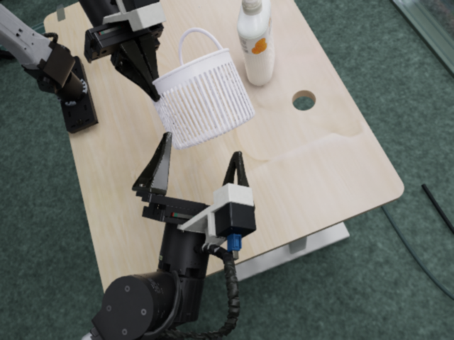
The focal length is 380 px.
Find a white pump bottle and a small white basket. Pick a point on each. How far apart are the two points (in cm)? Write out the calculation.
White pump bottle: pixel (260, 38), depth ≈ 70.1 cm
Small white basket: pixel (184, 74), depth ≈ 44.5 cm
Offset across the image ≈ 17.1 cm
Depth offset = 70.1 - 44.5 = 25.6 cm
Distance = √(offset across the image² + depth offset²) = √(17.1² + 25.6²) = 30.8 cm
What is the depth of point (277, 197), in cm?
74.9
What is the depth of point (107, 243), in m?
0.777
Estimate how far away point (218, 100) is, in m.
0.457
